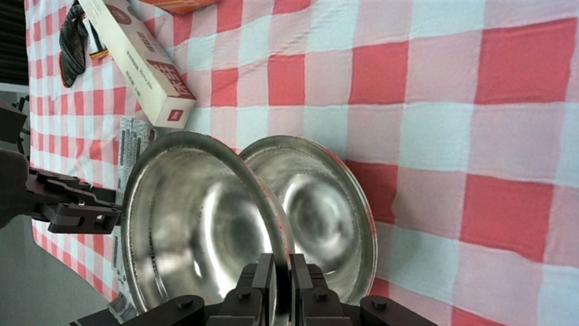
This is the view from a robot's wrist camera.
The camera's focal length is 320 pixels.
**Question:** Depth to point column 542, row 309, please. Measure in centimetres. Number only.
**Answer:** 17

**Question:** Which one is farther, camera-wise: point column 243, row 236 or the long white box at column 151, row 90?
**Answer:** long white box at column 151, row 90

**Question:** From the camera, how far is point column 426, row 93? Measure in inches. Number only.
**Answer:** 8

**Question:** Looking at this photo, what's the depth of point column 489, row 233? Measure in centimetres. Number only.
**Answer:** 18

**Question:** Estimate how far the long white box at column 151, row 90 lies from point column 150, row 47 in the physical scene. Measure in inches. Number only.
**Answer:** 3

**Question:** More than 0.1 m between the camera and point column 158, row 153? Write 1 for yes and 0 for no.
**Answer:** 1

